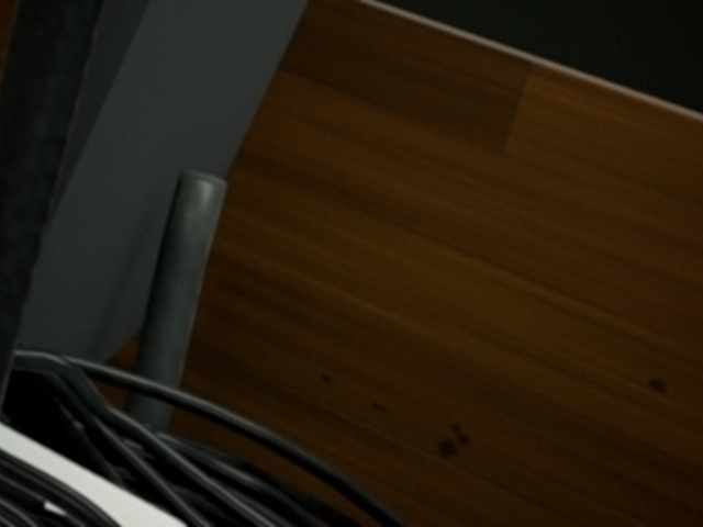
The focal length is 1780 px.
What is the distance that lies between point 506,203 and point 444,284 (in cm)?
8.9

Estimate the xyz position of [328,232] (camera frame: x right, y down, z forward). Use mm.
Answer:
(-19, -27, 1534)

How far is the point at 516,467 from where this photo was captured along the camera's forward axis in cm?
145.4

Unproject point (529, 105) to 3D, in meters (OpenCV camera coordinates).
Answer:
(0.144, -0.127, 1.435)

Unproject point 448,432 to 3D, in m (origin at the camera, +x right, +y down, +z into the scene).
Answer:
(0.081, 0.141, 1.484)

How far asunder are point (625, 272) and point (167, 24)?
1.521ft

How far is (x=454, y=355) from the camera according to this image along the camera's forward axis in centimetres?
147.9

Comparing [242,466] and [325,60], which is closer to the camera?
[242,466]

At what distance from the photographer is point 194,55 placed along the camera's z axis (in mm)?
1223

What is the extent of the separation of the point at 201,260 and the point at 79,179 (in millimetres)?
220

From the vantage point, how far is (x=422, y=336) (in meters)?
1.49

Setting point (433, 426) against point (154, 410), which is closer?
point (154, 410)

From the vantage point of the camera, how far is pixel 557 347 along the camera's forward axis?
4.697 feet

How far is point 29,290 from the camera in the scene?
56.4 cm

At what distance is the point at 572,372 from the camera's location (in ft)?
4.68

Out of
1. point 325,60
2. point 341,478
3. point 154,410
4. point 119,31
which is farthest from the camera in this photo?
point 325,60

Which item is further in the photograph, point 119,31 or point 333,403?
point 333,403

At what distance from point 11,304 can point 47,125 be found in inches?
2.32

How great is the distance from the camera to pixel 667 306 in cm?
138.4

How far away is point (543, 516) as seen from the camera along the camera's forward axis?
4.739ft

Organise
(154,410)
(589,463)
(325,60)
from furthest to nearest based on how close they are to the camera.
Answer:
(325,60), (589,463), (154,410)

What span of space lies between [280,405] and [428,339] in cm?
16.1

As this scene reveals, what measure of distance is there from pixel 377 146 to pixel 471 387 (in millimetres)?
219
